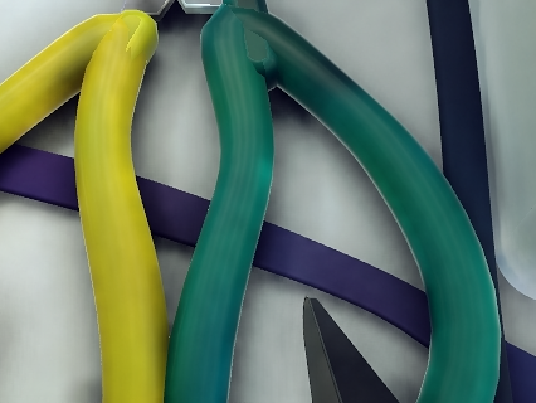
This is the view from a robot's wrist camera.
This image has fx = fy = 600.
left/right distance from the fingertips to the dark purple strip at (321, 263)
In m, please. 0.028 to the right
how far is the spot at pixel (449, 180) away from the gripper tips
In m, please. 0.058
How much left-right adjustment before the fingers are lined up with the spot at pixel (425, 265) (m)? 0.045 to the right
is the spot at pixel (329, 169) left of the jaws no
